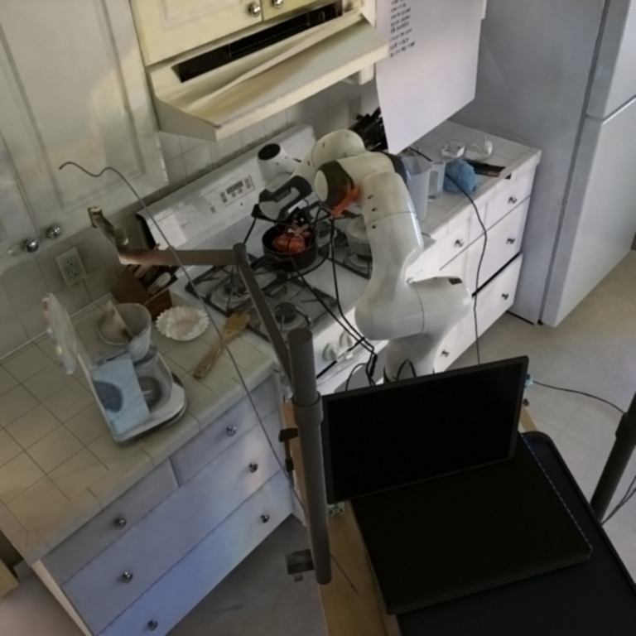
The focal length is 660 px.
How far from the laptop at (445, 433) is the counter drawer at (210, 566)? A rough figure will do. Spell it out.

One hundred twenty-eight centimetres.

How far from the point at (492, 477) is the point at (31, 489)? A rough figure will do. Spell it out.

One hundred nine centimetres.

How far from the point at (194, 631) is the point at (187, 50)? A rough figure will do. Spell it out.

One hundred eighty-two centimetres.

